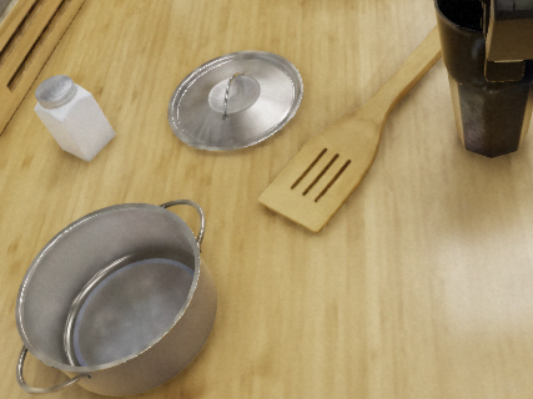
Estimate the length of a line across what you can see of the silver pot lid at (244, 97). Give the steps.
True span ~ 12.1 cm
Opposite edges: (168, 123), (301, 79)
Apparent span = sqrt((301 - 168)**2 + (123 - 79)**2) = 140 px
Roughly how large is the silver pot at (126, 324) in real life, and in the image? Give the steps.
True span ~ 12.6 cm
Opposite edges: (16, 300), (217, 296)
Apparent span = sqrt((217 - 16)**2 + (300 - 296)**2) = 201 px
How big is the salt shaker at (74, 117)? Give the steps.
True span ~ 7.3 cm
Opposite edges: (46, 79), (98, 151)
Apparent span = sqrt((98 - 46)**2 + (151 - 79)**2) = 89 px
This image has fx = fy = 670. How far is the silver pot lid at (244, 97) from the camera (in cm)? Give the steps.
Depth = focal length * true span / apparent span = 670 * 12.1 / 140 = 57.9 cm
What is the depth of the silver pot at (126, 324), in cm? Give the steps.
Depth = focal length * true span / apparent span = 670 * 12.6 / 201 = 42.0 cm
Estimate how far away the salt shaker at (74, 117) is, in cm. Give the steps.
Depth = focal length * true span / apparent span = 670 * 7.3 / 89 = 55.0 cm
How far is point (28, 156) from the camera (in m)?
0.589
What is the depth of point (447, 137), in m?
0.525
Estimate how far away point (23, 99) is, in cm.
63.6
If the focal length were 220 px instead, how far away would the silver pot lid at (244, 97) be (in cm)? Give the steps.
Depth = focal length * true span / apparent span = 220 * 12.1 / 140 = 19.0 cm
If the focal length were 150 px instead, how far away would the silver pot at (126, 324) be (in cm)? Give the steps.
Depth = focal length * true span / apparent span = 150 * 12.6 / 201 = 9.4 cm
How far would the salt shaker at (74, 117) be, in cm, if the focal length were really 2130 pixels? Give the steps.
Depth = focal length * true span / apparent span = 2130 * 7.3 / 89 = 174.7 cm
